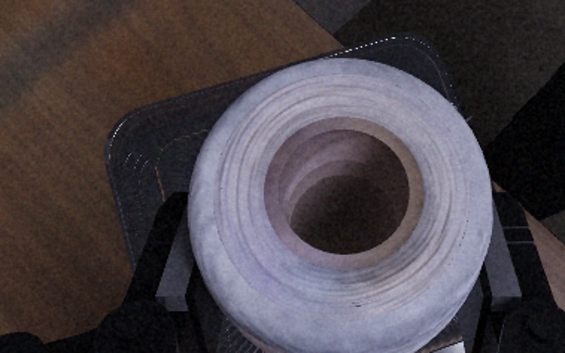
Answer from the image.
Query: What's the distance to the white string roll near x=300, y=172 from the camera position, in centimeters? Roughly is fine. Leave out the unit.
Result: 10
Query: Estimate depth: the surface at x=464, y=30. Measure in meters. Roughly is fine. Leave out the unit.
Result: 1.24
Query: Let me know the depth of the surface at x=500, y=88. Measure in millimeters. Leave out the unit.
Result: 1202
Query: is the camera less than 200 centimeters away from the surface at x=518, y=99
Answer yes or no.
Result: Yes
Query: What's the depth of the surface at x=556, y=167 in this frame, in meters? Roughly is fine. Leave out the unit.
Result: 0.73
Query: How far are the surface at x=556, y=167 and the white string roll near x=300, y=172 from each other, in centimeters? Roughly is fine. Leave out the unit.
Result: 72
